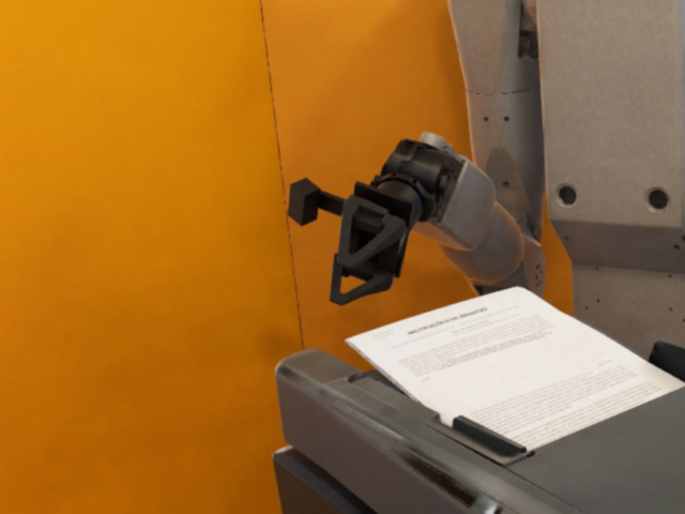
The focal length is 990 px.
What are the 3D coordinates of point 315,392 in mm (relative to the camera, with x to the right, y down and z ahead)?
(-23, 117, 854)

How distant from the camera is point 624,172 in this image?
1.21m

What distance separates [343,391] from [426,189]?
0.34 metres

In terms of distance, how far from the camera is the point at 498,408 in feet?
2.69

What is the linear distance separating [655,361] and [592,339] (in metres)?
0.07

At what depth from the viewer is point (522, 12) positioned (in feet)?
4.43

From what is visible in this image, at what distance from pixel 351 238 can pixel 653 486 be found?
0.48m

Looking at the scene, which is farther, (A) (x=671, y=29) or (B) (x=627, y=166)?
(B) (x=627, y=166)

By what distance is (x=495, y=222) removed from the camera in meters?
1.27

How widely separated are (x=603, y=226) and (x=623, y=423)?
1.849ft

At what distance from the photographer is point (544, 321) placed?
37.55 inches

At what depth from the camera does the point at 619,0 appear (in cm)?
115.4

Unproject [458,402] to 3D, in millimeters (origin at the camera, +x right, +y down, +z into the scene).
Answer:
(97, 122, 828)

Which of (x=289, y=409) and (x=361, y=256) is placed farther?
(x=361, y=256)

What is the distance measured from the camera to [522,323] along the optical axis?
0.95 m

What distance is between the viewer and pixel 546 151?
126.8 centimetres

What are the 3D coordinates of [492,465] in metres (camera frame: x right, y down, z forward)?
(0.104, 0.144, 0.684)

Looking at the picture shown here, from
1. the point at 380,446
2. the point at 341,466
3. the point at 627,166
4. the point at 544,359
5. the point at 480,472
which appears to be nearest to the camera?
the point at 480,472

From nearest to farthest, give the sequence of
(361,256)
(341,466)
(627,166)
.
(341,466) < (361,256) < (627,166)

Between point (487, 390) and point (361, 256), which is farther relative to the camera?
point (361, 256)

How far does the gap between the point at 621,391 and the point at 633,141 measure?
1.462 feet

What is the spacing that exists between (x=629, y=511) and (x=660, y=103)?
0.67m

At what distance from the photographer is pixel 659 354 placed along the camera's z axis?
2.867 feet
